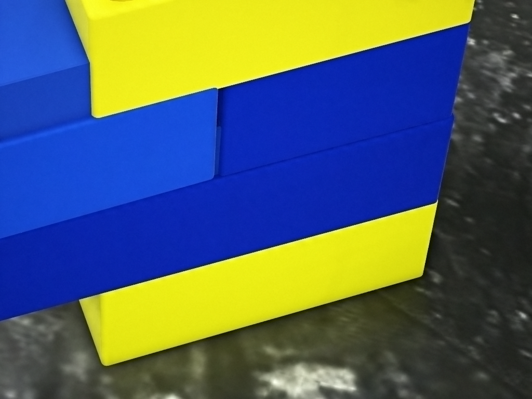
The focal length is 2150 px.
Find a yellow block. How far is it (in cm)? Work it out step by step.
Location: (233, 289)
Edges: (90, 333), (430, 238)
Size in the image = √((430 - 90)² + (333 - 238)²) = 353 px
Real size ≈ 9.7 cm
Depth = focal length · real size / size in the image = 2150 · 9.7 / 353 = 59.1 cm
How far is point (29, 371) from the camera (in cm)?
58.8
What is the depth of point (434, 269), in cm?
61.2
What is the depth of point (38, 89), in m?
0.479
